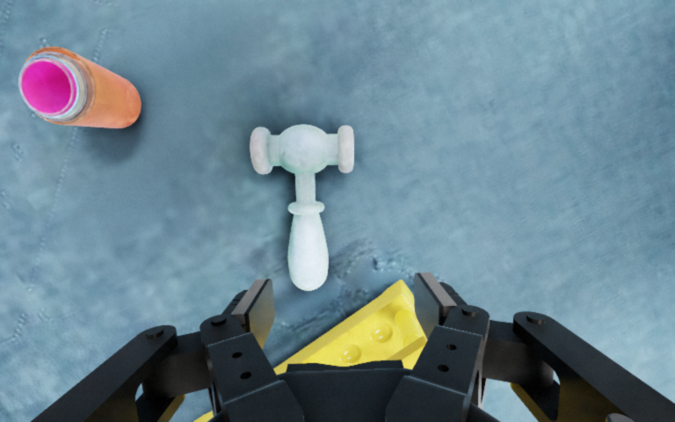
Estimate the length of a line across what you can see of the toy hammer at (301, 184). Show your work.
Physical size: about 12.1 cm
Opposite edges: (301, 124), (301, 289)
Size in pixels = 289 - 124 = 165 px
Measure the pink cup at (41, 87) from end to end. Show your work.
Physical size: about 3.3 cm
Opposite edges: (19, 87), (76, 87)
Size in pixels = 76 - 19 = 57 px
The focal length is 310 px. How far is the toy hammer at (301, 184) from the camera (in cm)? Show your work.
Depth = focal length * physical size / size in pixels = 310 * 12.1 / 165 = 22.7 cm
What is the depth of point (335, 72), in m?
0.239
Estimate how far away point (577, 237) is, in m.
0.258
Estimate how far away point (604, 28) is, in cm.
23.1
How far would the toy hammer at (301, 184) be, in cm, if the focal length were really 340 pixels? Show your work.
Depth = focal length * physical size / size in pixels = 340 * 12.1 / 165 = 24.9 cm
